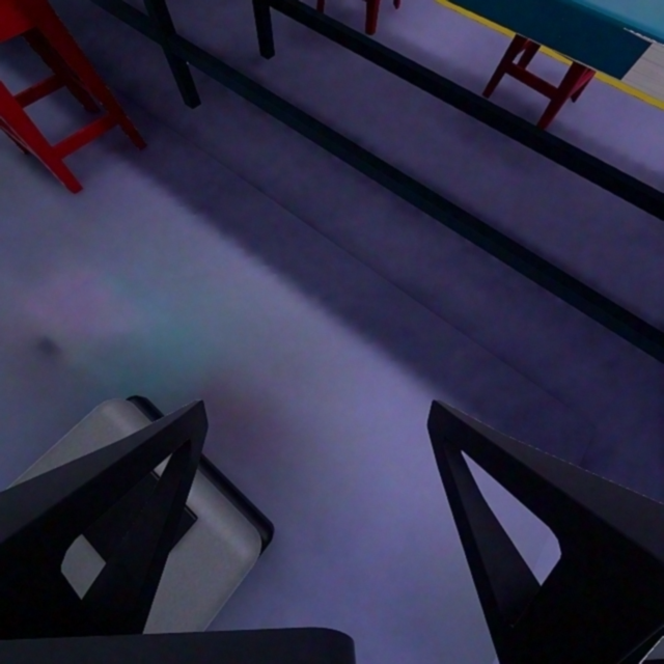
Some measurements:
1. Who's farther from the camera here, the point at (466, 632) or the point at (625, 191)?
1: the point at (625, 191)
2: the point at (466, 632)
1: the point at (625, 191)
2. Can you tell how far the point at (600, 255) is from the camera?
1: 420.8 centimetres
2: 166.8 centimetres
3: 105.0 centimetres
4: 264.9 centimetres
3: 105.0 centimetres
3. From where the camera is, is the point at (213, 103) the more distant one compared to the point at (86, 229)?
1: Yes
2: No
1: Yes
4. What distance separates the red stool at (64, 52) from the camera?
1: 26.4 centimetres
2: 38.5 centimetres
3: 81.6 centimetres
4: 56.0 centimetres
3: 81.6 centimetres
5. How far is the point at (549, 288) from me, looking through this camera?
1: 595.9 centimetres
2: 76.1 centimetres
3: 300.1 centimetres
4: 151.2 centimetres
2: 76.1 centimetres
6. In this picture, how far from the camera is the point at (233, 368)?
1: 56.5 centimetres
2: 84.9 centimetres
2: 84.9 centimetres
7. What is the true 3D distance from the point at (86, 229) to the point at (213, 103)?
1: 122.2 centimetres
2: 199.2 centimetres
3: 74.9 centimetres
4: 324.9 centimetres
3: 74.9 centimetres
